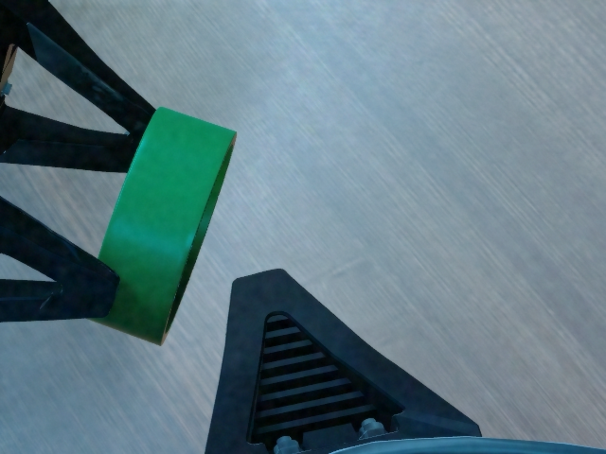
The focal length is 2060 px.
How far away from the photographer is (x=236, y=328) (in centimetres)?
52.4

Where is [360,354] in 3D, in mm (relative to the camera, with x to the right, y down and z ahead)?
(14, 32, 516)

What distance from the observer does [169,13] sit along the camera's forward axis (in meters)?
0.896

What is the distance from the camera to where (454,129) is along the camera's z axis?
86.3cm

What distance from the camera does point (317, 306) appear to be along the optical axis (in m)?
0.529

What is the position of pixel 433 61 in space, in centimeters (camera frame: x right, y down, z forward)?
(5.6, -7.1, 88.3)

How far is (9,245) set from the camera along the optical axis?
56.9 cm

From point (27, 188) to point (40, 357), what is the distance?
0.081 m

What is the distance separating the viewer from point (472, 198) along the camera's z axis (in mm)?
843

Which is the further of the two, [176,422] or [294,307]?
[176,422]

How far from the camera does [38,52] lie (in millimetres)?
622

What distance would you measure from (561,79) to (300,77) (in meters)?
0.111

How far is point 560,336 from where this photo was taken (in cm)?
80.7

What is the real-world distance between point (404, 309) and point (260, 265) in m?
0.061

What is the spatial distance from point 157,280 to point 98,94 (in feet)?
0.249

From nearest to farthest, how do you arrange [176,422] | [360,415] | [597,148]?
[360,415] → [176,422] → [597,148]

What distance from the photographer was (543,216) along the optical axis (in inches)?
33.01

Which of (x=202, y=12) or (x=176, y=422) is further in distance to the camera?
(x=202, y=12)

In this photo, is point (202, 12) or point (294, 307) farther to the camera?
point (202, 12)

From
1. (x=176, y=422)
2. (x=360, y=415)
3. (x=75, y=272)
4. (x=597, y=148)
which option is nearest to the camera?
(x=360, y=415)

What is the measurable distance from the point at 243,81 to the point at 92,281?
310 mm

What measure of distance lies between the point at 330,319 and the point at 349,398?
0.080 feet

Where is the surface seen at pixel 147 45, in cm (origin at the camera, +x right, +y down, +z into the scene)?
(-6.7, -7.8, 88.6)
